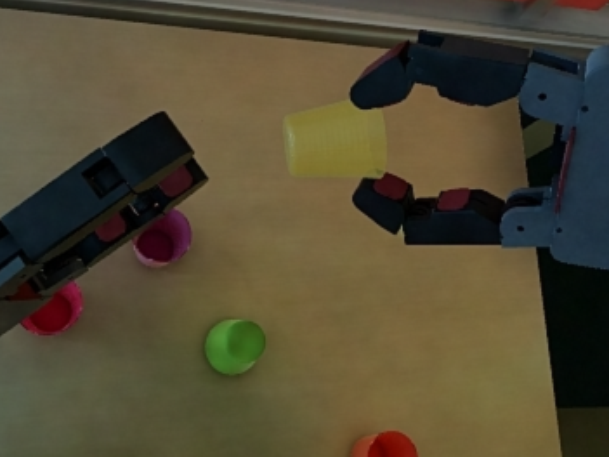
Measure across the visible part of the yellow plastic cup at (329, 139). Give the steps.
Actual span ≈ 8.8 cm
Endpoints: (284, 139), (386, 139)
Apparent span = 386 - 284 = 102 px
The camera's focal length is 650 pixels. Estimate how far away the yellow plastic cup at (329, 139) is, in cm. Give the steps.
Distance from the camera = focal length * actual span / apparent span = 650 * 8.8 / 102 = 56.1 cm
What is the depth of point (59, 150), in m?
0.893
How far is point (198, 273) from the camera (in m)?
0.920
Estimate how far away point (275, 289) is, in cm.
95.3
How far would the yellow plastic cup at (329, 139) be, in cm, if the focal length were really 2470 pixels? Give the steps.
Distance from the camera = focal length * actual span / apparent span = 2470 * 8.8 / 102 = 213.1 cm
